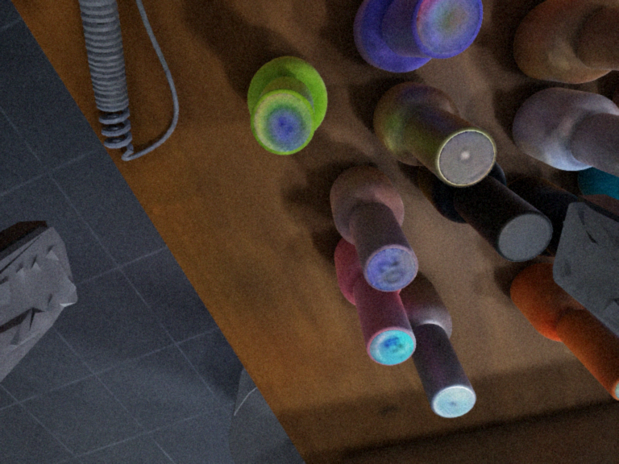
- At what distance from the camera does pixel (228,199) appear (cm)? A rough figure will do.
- 20 centimeters.
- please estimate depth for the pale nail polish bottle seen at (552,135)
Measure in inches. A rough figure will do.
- 6 inches.
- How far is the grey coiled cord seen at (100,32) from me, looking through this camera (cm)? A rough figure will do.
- 14 centimeters.
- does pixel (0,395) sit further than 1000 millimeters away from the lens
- Yes.
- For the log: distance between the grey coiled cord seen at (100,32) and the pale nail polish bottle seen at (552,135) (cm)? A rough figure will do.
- 18 centimeters.
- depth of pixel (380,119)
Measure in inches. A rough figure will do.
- 7 inches.
